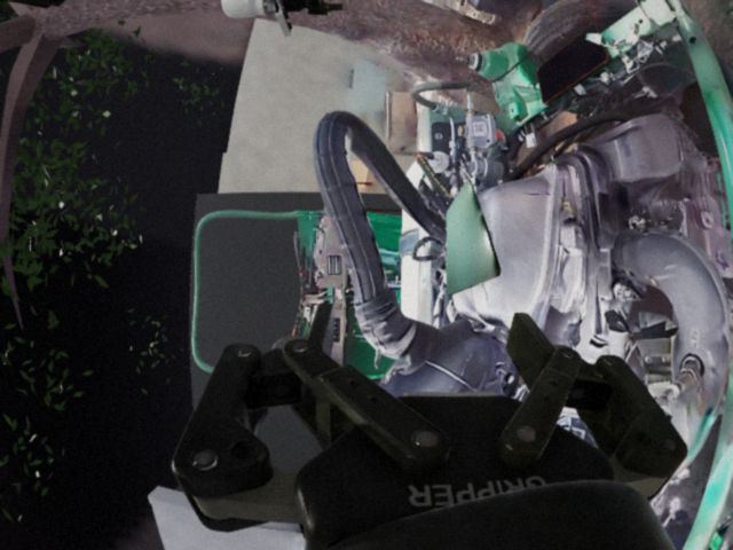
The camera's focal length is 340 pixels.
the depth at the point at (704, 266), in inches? It's 5.9 inches away.
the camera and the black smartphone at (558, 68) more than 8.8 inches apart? yes
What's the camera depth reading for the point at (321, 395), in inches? I'd say 3.6 inches.
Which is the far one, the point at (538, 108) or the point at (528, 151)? The point at (528, 151) is further away.
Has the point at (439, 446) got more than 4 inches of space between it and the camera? no
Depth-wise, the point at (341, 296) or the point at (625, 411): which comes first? It's the point at (625, 411).
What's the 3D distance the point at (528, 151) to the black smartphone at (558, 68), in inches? ~42.6 inches
